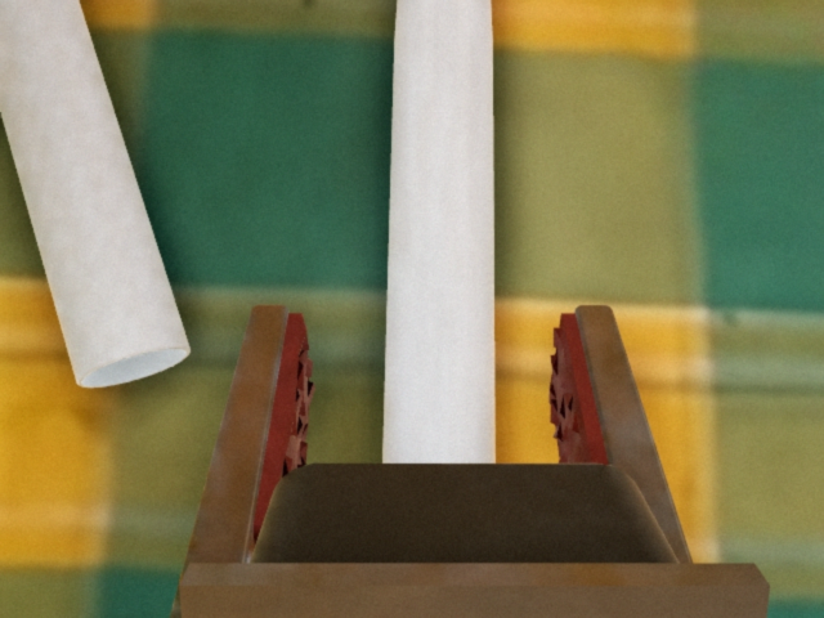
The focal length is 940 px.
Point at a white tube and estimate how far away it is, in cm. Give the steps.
Pixel: (439, 341)
Endpoints: (388, 231), (494, 231)
Size in pixels = 494 - 388 = 106 px
True size ≈ 1.7 cm
Distance from the camera = focal length × true size / size in pixels = 940 × 1.7 / 106 = 15.1 cm
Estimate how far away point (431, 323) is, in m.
0.143
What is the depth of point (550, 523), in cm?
5.2
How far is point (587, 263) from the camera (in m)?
0.162
